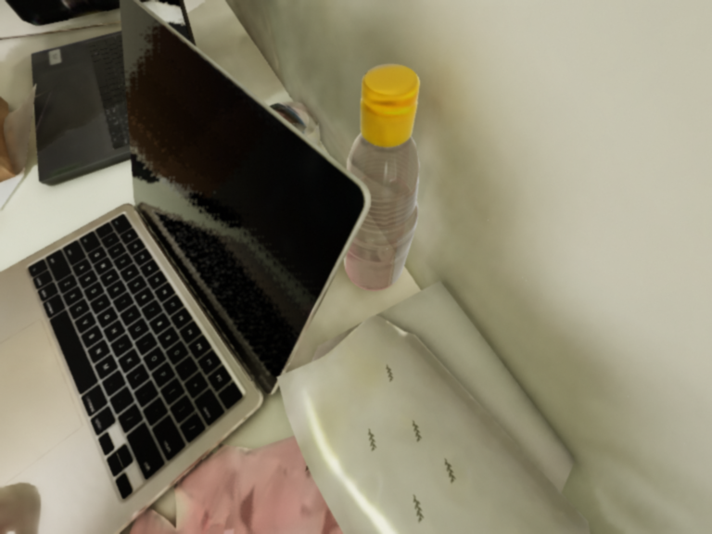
Measure the spot at pixel (670, 258) to the laptop @ (273, 236), straight line. Report lengths in millimetres. Format: JSON
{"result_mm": 188}
Report the depth value at the spot at pixel (566, 189). Report lengths in millimetres. Format: JSON
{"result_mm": 118}
Compute the depth of the laptop @ (273, 236) in camera coordinates. Report lengths in millimetres. Format: JSON
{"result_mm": 186}
Need the closer of the spot at pixel (256, 502) and the spot at pixel (670, 258) to the camera. Format: JSON
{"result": "spot at pixel (670, 258)"}
The spot at pixel (165, 160) is further than the spot at pixel (666, 114) by how much, in millimetres? Format: JSON
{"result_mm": 183}
Give an estimate of the distance between the spot at pixel (666, 114) and the spot at pixel (566, 189). Report lengths in millimetres. Format: JSON
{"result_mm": 38}
I want to know how far the spot at pixel (290, 247) is from the camera. Report lengths in millimetres. Format: JSON
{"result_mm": 178}
Find the depth of the spot at pixel (605, 485). Report lengths in millimetres. Format: JSON
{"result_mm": 172}
